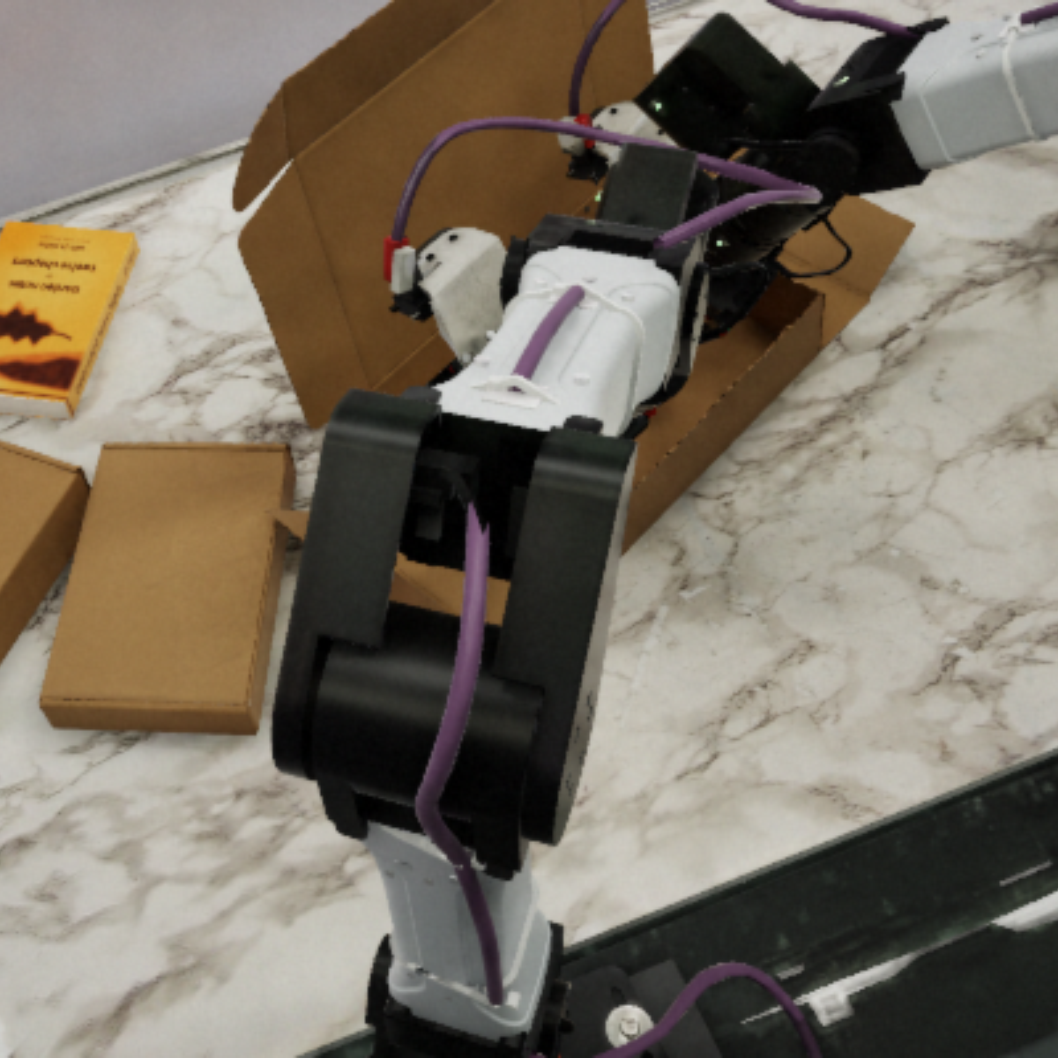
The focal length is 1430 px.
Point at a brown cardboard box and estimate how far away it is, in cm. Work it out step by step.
Pixel: (160, 596)
Edge pixels: (72, 571), (277, 601)
Span in the image = sqrt((277 - 72)**2 + (601 - 571)**2) = 207 px
True span ~ 13.6 cm
Distance = focal length * true span / span in the image = 1430 * 13.6 / 207 = 94.0 cm
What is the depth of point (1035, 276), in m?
1.018
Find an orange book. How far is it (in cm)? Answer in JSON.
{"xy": [17, 347], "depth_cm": 106.6}
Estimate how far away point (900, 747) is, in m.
0.829
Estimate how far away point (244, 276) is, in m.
1.111
